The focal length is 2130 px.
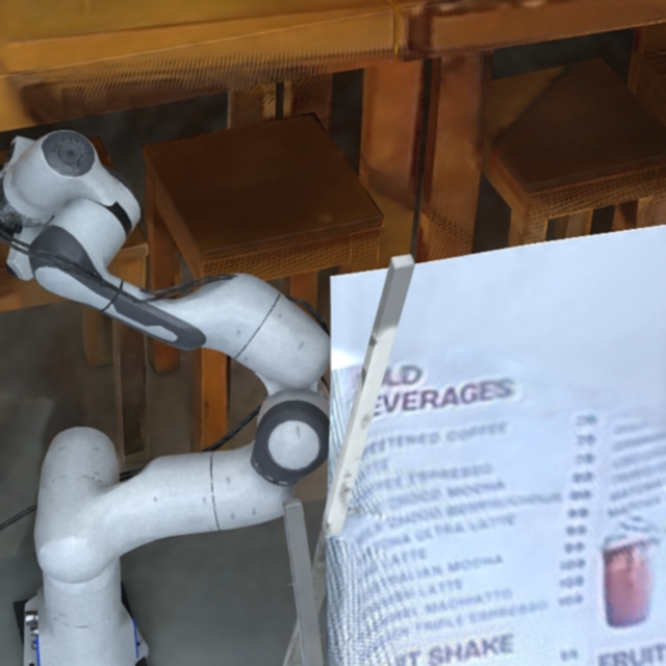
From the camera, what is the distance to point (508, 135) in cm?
349.4

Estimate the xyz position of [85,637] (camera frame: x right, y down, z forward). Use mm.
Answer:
(-354, 436, 3058)

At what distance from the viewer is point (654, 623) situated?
8.352 feet

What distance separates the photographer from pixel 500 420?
2.361 meters

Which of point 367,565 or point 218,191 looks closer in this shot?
point 367,565

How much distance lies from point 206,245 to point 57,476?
0.484m

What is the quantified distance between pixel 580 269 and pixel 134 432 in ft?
4.348

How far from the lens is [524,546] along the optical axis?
96.49 inches

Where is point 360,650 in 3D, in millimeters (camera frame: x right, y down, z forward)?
(31, 362, 2432)

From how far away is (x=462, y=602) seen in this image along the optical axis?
8.052ft

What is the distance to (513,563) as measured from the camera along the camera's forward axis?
8.057ft

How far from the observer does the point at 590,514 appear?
2459 mm

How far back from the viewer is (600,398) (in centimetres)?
239.2

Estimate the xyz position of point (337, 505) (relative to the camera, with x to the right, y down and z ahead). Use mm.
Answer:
(5, 186, 2298)

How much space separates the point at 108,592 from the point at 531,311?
0.971 m

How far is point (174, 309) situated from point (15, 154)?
1.059ft

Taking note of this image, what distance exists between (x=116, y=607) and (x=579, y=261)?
106.2 centimetres

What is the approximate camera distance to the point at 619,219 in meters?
3.901

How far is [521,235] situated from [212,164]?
1.689ft

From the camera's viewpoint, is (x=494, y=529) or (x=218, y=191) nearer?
(x=494, y=529)

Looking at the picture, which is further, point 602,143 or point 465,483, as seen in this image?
point 602,143
